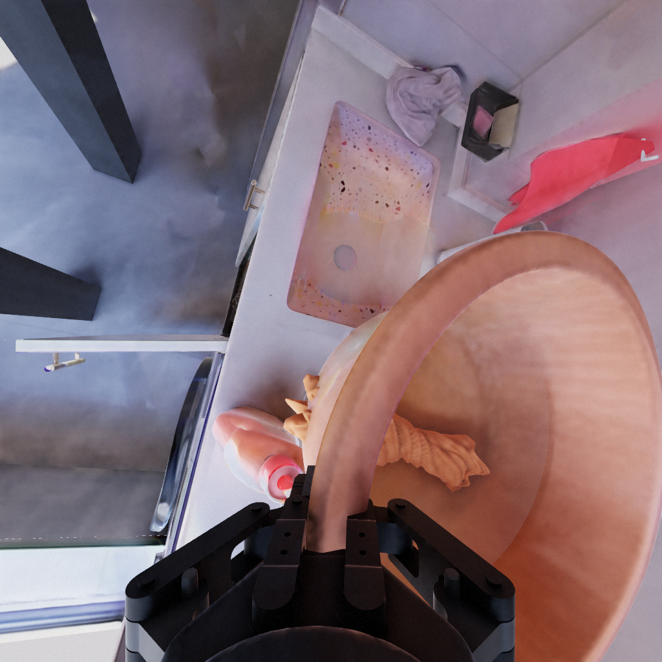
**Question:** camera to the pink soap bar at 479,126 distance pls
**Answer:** 0.626 metres

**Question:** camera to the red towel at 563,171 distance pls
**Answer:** 0.574 metres

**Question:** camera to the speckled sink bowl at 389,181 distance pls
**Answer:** 0.826 metres

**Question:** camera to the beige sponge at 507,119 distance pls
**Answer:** 0.626 metres

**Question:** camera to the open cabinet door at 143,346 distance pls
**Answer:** 0.539 metres

